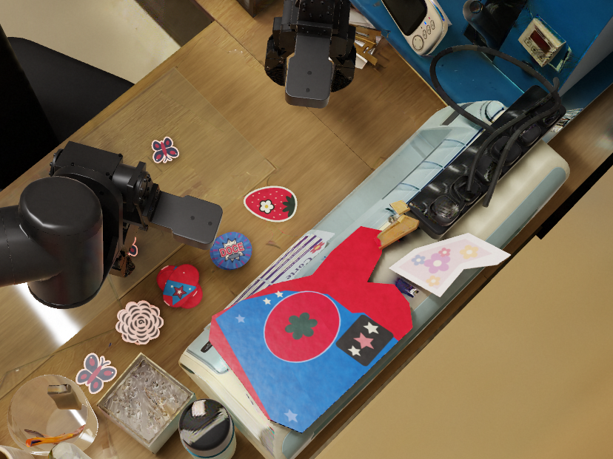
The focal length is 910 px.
Where along the depth axis is point (487, 196), counting from the camera? No need to be exact. Reply in plain English. In this image, the depth of point (487, 196) is roughly 103 centimetres.
Where along the depth axis is point (198, 351), counting from the camera? No need to be exact. Reply in plain English. In this image, the depth of point (198, 351) is roughly 108 centimetres.
Where along the depth axis is point (216, 248), counting from the camera? No need to be exact. Reply in plain English. In this image, the depth of point (216, 248) is roughly 121 centimetres.
Where along the depth axis is the flower print paper cutout @ (423, 262), counting from the camera? No need to be exact. Reply in plain English. In this image, the depth of the flower print paper cutout @ (423, 262) is roughly 104 centimetres.
Where along the depth axis is point (392, 278), counting from the camera? No need to be exact. Reply in plain English. In this image, the depth of point (392, 278) is roughly 104 centimetres.
Where along the depth axis is point (594, 59), counting from the camera? No need to be exact. Reply in plain English. In this image, the depth of point (594, 59) is roughly 122 centimetres.
What's the length of the vector from point (594, 59) to point (18, 273)? No need to be exact. Reply in plain English. The straight-line distance between point (594, 59) and point (18, 273) is 80 centimetres.
From where the camera stands, is point (333, 208) or point (18, 273) closer? Reply in plain English. In the comparison between point (333, 208) and point (18, 273), the closer to the camera is point (18, 273).
